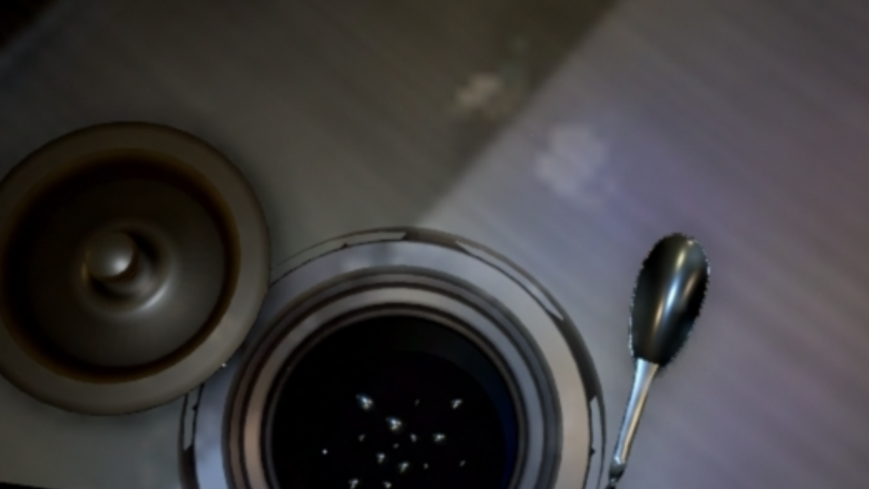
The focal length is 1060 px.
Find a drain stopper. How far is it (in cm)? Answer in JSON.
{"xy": [115, 293], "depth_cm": 28.9}
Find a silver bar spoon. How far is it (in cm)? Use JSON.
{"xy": [663, 333], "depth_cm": 29.2}
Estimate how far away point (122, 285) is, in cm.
29.0
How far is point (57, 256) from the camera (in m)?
0.29
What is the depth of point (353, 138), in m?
0.31
